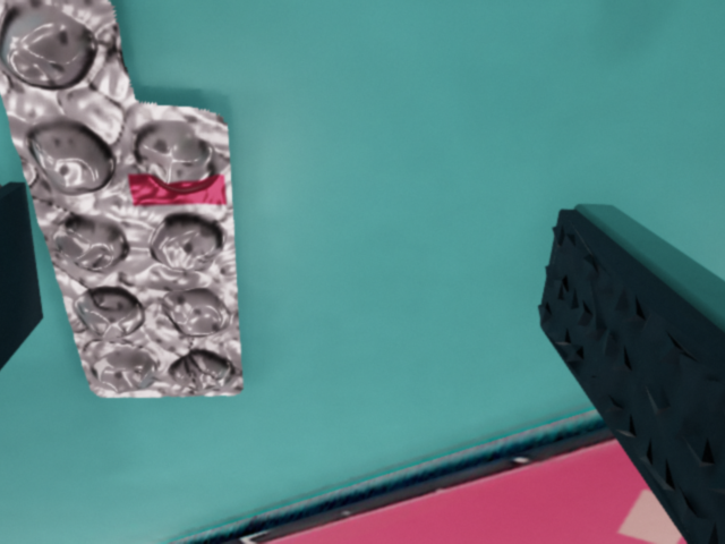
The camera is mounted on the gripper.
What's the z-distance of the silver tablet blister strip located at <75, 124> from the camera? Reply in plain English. Approximately 11 cm.
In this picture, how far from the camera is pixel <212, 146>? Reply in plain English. It's about 12 cm away.
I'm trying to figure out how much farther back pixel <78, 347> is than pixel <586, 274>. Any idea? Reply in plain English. Around 7 cm, I think.
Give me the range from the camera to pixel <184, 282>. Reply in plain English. 14 cm.
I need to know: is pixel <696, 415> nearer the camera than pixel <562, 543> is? yes
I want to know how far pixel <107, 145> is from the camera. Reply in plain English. 12 cm, roughly.
